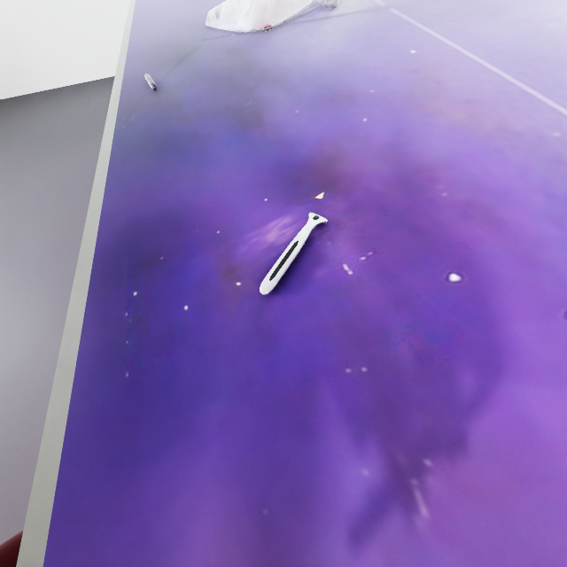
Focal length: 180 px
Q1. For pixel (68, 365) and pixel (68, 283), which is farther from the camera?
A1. pixel (68, 283)

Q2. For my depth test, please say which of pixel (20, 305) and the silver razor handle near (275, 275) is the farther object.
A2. pixel (20, 305)

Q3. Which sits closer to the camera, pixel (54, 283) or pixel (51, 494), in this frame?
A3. pixel (51, 494)

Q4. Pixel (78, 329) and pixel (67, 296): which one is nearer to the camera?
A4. pixel (78, 329)

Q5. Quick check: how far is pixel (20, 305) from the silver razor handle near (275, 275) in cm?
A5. roughly 176.5cm

